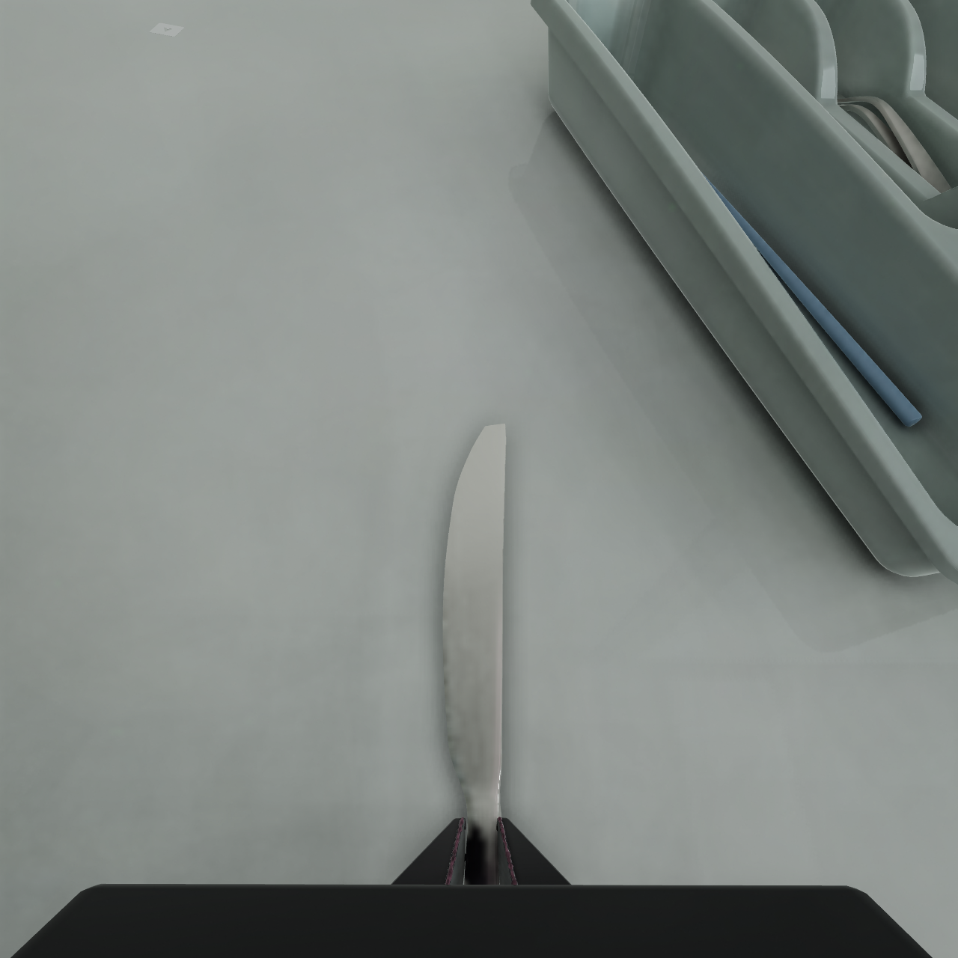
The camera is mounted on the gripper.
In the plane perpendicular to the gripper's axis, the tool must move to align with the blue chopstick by 0.17 m right and 0.10 m up.
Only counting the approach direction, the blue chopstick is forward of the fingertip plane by 0.10 m.
